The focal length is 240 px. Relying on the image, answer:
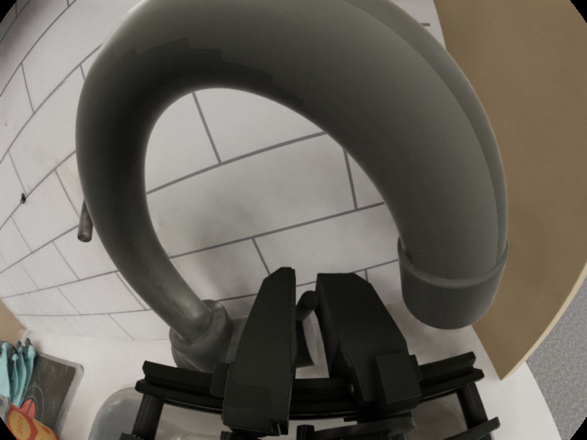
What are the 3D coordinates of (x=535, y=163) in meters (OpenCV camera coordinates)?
(0.075, -0.017, 0.047)

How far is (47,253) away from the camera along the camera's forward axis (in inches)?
4.66

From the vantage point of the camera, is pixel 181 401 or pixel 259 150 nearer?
pixel 181 401

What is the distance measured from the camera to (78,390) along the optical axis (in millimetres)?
117

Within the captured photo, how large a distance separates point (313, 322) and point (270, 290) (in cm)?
9.0

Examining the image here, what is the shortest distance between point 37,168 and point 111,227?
111 mm

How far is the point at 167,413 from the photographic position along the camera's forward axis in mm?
112

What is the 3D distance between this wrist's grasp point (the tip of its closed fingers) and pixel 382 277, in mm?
61

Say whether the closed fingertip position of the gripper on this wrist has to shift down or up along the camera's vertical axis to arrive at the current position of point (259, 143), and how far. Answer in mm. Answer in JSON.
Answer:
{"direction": "up", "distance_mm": 56}

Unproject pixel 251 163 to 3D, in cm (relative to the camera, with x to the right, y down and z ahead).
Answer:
(-1.7, -2.3, 9.5)

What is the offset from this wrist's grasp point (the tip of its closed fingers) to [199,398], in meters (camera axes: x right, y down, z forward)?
(-0.028, 0.018, -0.042)

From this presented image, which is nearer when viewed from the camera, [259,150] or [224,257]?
[259,150]

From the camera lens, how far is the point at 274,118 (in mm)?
86

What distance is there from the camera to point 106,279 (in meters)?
0.129

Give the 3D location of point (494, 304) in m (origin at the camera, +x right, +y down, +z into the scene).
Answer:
(0.094, 0.040, 0.082)

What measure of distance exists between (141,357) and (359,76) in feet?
0.724

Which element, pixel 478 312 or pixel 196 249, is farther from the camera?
pixel 196 249

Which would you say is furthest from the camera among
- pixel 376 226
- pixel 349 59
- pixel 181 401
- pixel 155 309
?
pixel 376 226

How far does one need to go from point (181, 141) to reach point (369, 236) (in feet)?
0.313

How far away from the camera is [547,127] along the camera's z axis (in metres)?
0.038

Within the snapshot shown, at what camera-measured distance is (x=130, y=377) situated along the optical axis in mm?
131

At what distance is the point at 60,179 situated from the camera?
0.092 m

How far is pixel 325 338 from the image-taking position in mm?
73

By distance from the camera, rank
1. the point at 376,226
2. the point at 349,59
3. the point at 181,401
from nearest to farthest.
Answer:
the point at 349,59
the point at 181,401
the point at 376,226

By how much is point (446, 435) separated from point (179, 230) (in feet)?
0.566

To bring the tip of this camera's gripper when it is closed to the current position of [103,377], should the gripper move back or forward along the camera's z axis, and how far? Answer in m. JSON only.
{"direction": "forward", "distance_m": 0.043}

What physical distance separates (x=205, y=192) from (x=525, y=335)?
150 millimetres
